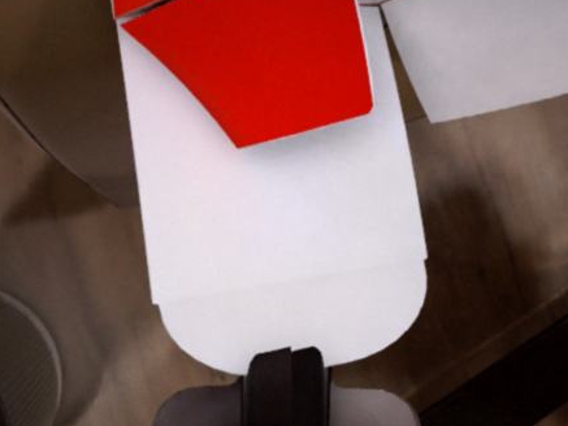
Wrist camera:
> the depth at the spot at (176, 396) (centimetres)?
9.6 centimetres
> Check whether the distance from the camera to the spot at (528, 18) is below 5.1 centimetres. Answer yes or no.
no
> is the spot at (291, 21) behind the spot at (393, 151) depth-wise
Answer yes or no.
no
> camera to the spot at (261, 259) distance pls
Use centimetres.
10.1 centimetres
> What is the depth value of the spot at (307, 350) (centimetres)?
9.9 centimetres
> If you stretched a string from the spot at (528, 18) straight to the spot at (354, 292), how long would it be (centimetres)?
4.8 centimetres
> Report the depth value at the spot at (354, 292). Use centimetres.
10.3 centimetres
